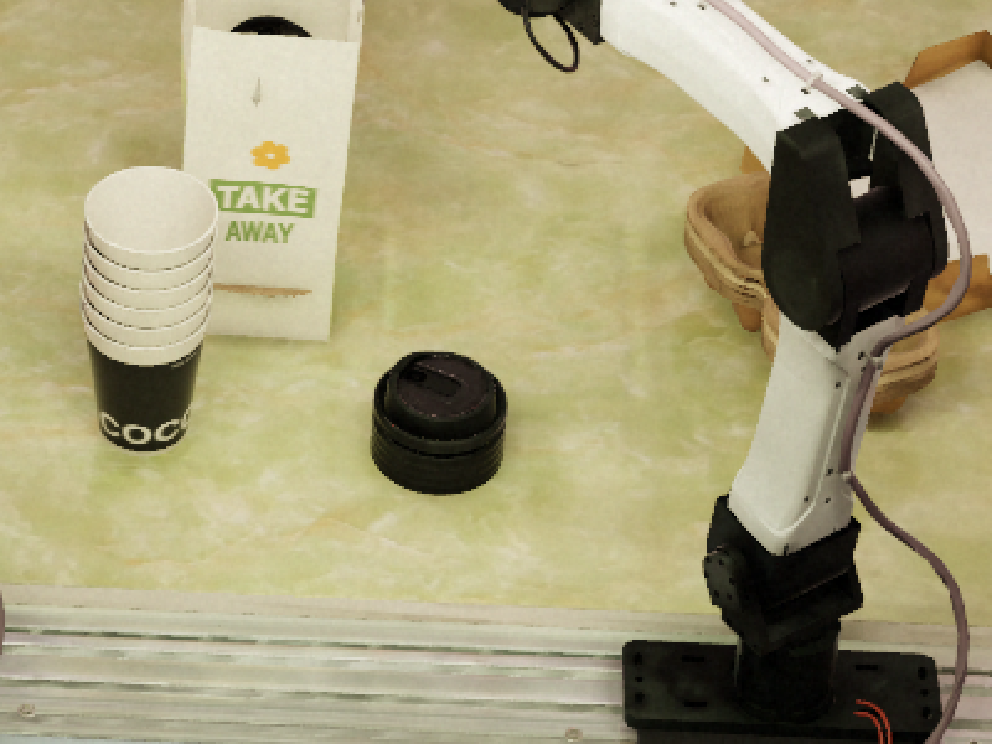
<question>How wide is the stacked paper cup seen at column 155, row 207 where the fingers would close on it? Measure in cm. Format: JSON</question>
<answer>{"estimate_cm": 9}</answer>
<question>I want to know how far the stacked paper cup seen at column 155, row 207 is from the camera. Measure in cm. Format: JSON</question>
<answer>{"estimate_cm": 316}</answer>
